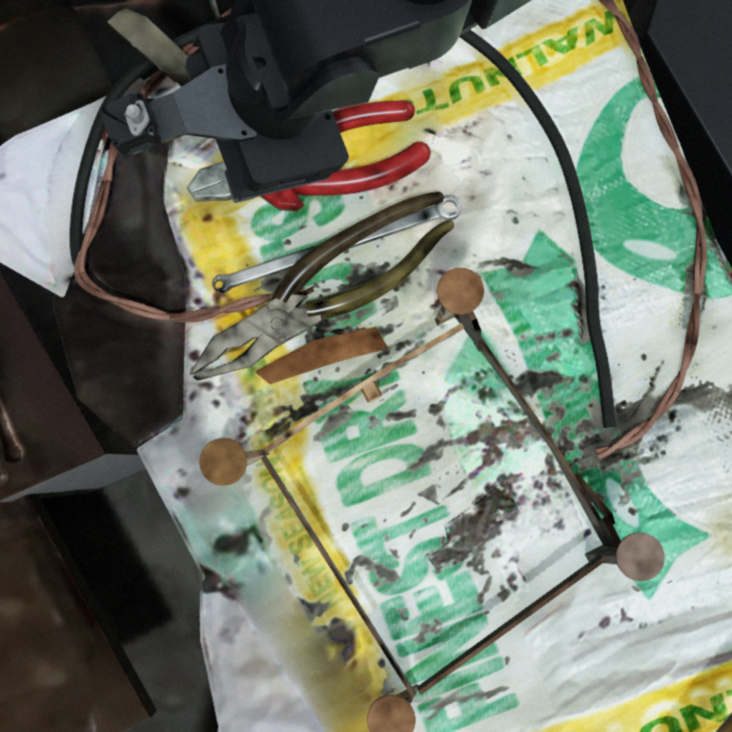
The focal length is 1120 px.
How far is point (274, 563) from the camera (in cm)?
82.0
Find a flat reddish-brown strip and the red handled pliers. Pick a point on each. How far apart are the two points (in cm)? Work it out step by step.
Flat reddish-brown strip: at (369, 344), depth ≈ 82.7 cm
Red handled pliers: at (405, 158), depth ≈ 82.4 cm
Offset across the image ≈ 13.9 cm
Depth offset = 82.7 − 82.4 = 0.3 cm
Total distance = √(offset across the image² + depth offset²) = √(13.9² + 0.3²) = 13.9 cm
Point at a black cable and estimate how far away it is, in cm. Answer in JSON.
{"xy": [589, 299], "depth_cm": 82.1}
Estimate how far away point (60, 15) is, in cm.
123.0
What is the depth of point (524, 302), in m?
0.832
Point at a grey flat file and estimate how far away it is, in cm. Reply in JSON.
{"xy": [157, 50], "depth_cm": 83.6}
